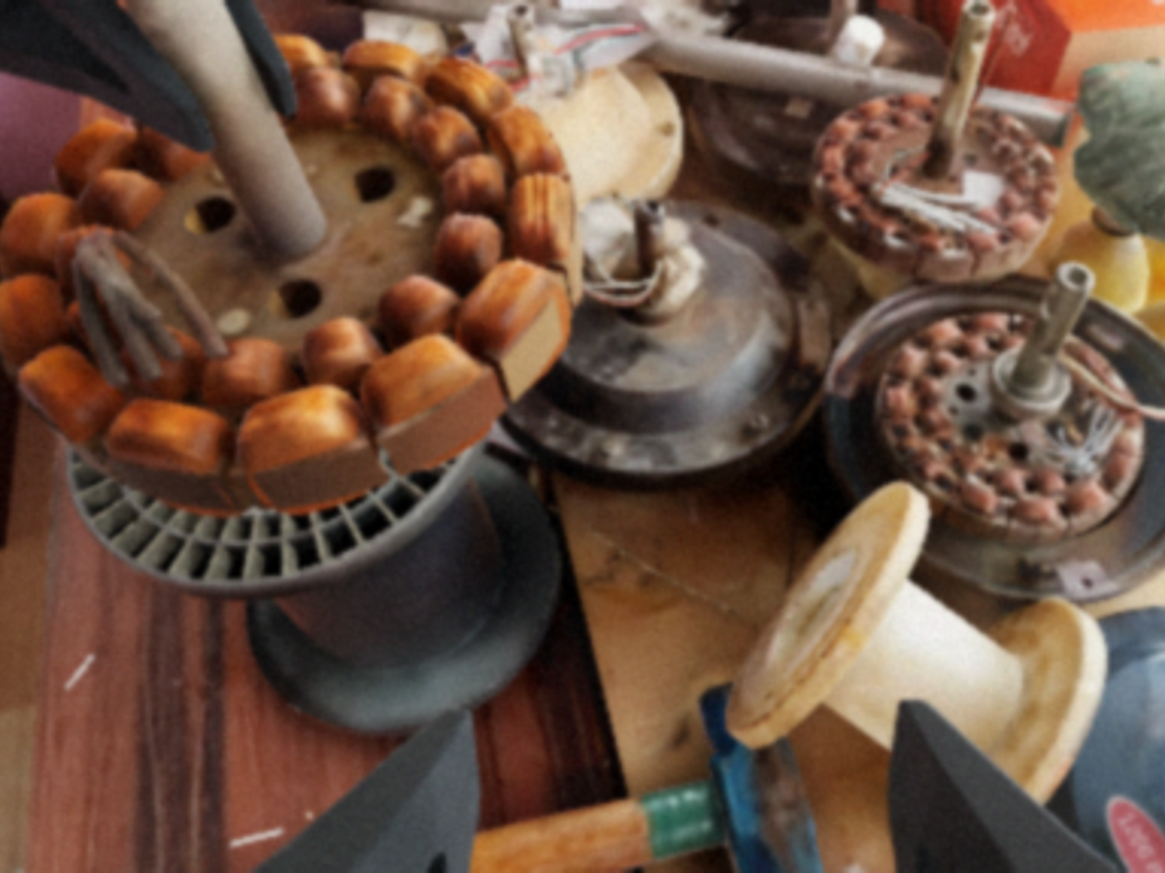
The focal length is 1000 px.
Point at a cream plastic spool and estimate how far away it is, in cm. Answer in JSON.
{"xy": [857, 586], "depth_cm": 36.5}
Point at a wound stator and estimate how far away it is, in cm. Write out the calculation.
Pixel: (969, 383)
Endpoints: (942, 321), (1116, 508)
Span in the image = √((1116 − 942)² + (508 − 321)²) = 255 px
Real span ≈ 12.0 cm
Depth = focal length × real span ÷ span in the image = 1000 × 12.0 ÷ 255 = 47.1 cm
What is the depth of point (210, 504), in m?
0.197
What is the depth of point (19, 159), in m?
1.573
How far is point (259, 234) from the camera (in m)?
0.213
